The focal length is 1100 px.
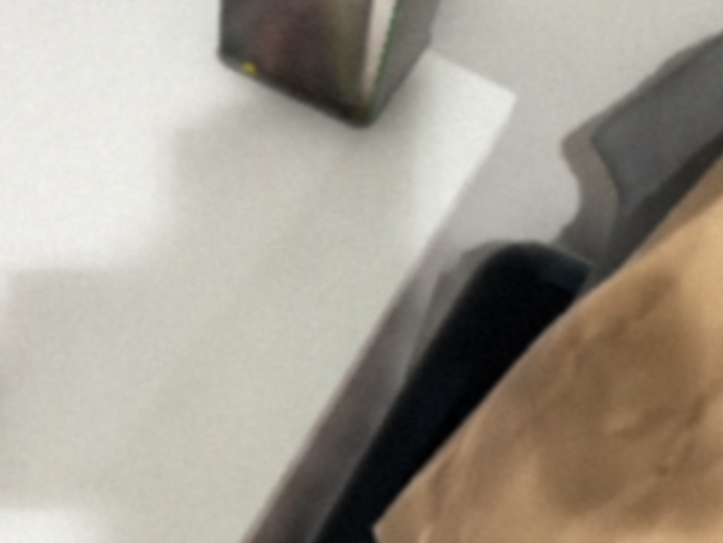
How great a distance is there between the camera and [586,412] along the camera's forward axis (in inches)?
12.92

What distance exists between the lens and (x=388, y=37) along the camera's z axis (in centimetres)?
40.1

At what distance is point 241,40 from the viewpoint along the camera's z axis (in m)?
0.433

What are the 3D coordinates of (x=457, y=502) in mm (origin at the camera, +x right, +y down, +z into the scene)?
(32, 76, 358)

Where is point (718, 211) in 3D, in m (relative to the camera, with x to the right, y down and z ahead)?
(0.113, -0.019, 0.337)

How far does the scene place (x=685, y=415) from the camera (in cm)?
31.2

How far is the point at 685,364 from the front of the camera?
321 millimetres

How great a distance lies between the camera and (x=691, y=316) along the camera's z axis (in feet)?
1.073

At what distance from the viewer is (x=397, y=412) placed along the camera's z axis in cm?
43.2

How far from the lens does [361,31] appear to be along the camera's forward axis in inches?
15.74

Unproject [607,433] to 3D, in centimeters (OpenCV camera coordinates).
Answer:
(7.3, 4.8, 32.0)

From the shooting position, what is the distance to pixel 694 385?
1.036 feet
